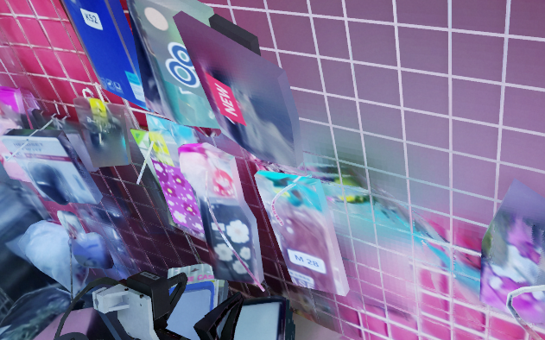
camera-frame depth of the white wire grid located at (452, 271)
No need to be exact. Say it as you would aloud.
Sixty-eight centimetres.
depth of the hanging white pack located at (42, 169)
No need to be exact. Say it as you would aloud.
Ninety-five centimetres.
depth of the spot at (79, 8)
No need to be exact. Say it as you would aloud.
Sixty centimetres.
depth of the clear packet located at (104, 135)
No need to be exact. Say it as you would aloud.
Eighty-nine centimetres.
